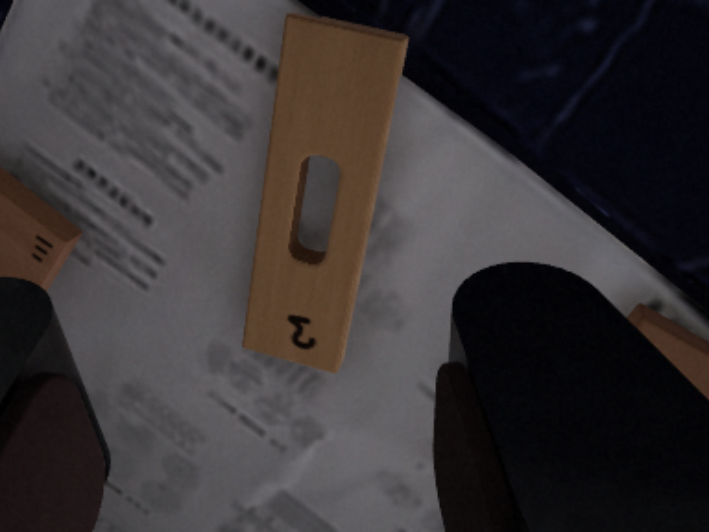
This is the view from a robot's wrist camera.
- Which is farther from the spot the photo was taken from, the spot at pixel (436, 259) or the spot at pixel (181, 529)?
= spot at pixel (181, 529)
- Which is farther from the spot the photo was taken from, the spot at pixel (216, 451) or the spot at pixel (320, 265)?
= spot at pixel (216, 451)
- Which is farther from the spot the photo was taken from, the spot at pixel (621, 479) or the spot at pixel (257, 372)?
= spot at pixel (257, 372)
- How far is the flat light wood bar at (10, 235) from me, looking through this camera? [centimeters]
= 21.3
